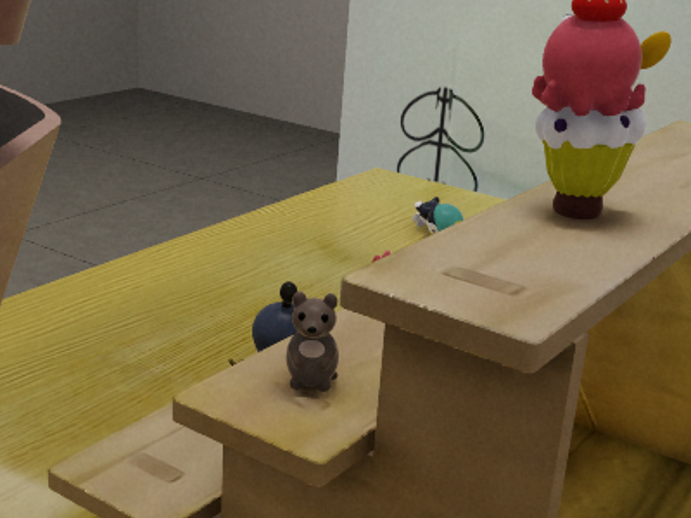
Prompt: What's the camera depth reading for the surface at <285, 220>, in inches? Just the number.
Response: 33.0

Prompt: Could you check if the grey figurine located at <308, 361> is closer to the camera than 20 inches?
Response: Yes.

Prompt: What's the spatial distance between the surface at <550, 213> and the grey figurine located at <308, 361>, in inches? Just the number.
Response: 3.9

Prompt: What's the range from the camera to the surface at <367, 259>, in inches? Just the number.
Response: 30.1

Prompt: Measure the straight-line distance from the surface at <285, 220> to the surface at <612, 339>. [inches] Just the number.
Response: 14.6

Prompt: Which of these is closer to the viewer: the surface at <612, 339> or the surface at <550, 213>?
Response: surface at <550, 213>

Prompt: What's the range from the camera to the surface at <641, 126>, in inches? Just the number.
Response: 13.1

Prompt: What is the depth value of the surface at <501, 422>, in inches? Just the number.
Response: 11.6

